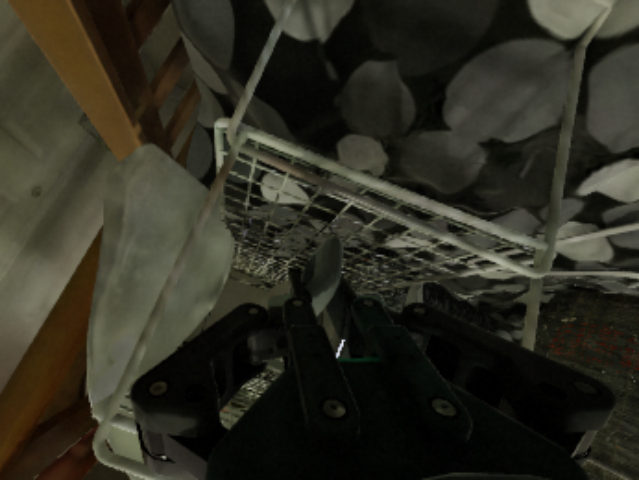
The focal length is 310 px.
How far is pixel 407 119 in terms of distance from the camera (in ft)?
1.160

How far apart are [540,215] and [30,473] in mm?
912

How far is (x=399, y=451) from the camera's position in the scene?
7.0 centimetres

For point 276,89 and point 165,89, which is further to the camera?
point 165,89

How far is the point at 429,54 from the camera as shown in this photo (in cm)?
29.4

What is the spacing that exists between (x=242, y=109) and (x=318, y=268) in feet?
0.419

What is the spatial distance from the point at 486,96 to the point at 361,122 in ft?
0.395

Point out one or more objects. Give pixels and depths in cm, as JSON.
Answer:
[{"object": "wire shelf", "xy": [111, 414], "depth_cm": 13.2}, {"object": "white wire rack", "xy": [551, 253], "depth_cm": 23.5}]

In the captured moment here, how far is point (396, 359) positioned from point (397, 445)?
24 mm

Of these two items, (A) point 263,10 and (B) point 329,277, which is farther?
(A) point 263,10

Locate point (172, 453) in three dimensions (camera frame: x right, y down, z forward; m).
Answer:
(-0.039, 0.056, 0.070)

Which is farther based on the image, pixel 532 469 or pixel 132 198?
pixel 132 198

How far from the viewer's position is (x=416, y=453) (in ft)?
0.230

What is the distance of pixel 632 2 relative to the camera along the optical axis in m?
0.266

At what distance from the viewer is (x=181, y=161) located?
0.564 m

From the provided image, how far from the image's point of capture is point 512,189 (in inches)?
16.31

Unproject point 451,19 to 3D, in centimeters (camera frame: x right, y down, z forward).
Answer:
(9.2, -16.9, 27.7)

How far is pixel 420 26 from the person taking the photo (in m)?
0.278
